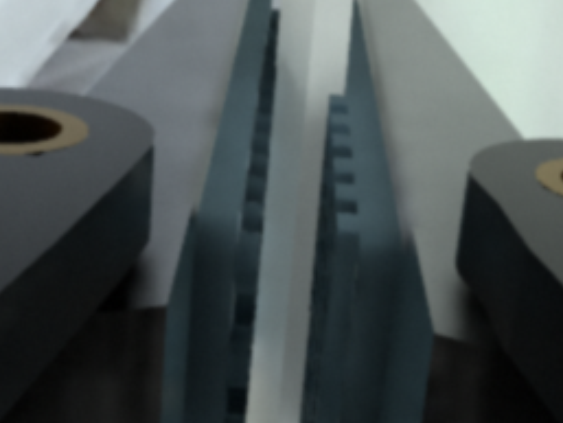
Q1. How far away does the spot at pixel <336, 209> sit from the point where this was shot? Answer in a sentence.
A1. The spot at pixel <336, 209> appears at a camera distance of 61 mm.

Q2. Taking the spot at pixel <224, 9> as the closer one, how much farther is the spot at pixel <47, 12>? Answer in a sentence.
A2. The difference in camera distance, the spot at pixel <47, 12> minus the spot at pixel <224, 9>, is 100 mm.

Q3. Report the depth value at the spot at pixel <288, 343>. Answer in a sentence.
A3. In this image, the depth of the spot at pixel <288, 343> is roughly 82 mm.

